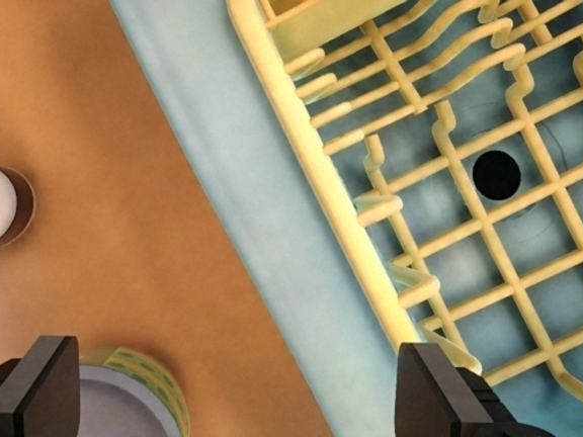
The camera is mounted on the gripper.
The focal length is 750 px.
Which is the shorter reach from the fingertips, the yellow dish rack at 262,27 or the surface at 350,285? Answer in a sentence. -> The closer one is the surface at 350,285.
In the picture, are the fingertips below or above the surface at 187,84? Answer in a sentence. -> In the picture, the fingertips are below the surface at 187,84.
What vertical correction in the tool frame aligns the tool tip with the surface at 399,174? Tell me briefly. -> Should be 2.6 centimetres up.
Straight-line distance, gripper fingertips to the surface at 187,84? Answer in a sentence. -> The surface at 187,84 is 9.3 centimetres away.
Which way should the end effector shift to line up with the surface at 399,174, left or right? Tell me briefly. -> Right for the surface at 399,174.
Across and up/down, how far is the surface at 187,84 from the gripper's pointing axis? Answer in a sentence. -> Move the gripper 1.5 centimetres left and 5.8 centimetres up.
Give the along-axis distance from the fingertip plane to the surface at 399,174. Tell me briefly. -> Something like 12.0 centimetres.
